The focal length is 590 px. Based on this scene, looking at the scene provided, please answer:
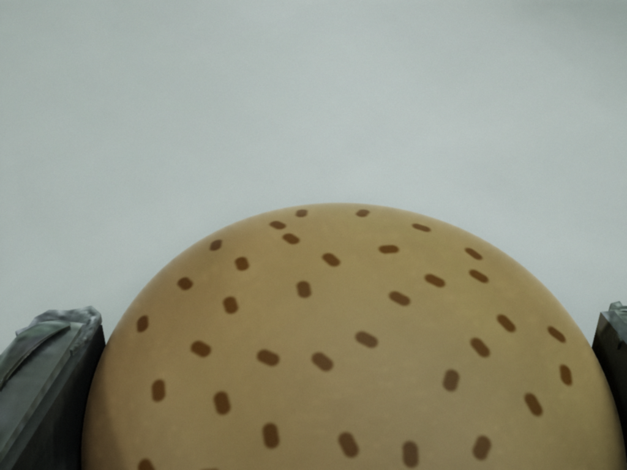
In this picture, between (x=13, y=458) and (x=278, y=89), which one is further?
(x=278, y=89)

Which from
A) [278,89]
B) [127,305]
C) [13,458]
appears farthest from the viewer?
[278,89]

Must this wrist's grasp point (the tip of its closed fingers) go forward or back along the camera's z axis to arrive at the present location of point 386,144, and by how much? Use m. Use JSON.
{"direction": "forward", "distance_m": 0.074}

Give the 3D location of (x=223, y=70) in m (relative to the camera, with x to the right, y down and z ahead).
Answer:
(-0.026, -0.048, 0.172)

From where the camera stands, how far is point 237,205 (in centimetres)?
15.3

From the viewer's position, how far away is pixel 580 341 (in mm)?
72

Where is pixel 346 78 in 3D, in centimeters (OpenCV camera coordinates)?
(1.0, -4.6, 17.1)

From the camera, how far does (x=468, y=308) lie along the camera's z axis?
67 mm

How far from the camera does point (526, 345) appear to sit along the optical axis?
6.6 centimetres

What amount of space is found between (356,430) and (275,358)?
0.037 ft

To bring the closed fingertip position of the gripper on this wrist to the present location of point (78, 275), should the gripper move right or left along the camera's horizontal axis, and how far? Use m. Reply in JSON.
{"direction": "left", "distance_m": 0.063}

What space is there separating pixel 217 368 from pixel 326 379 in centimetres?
1.2

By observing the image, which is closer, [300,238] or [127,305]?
[300,238]

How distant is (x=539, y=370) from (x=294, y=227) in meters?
0.03

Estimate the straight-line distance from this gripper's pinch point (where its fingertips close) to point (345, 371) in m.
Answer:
0.03

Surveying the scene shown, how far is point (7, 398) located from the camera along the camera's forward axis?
0.06 metres

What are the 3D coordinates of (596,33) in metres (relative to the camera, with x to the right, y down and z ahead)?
(0.086, -0.061, 0.179)

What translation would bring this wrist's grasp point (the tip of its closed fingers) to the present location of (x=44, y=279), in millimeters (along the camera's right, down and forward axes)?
(-71, -6, 56)

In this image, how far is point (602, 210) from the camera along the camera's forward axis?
0.15 m

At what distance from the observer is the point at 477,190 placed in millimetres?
155

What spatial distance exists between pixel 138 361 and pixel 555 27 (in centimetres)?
16.7

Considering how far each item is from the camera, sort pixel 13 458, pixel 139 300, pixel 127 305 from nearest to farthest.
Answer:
pixel 13 458, pixel 139 300, pixel 127 305

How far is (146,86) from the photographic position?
0.17 metres

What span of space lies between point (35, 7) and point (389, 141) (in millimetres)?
118

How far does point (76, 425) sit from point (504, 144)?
0.13m

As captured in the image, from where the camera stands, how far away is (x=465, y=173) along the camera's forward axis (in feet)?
0.52
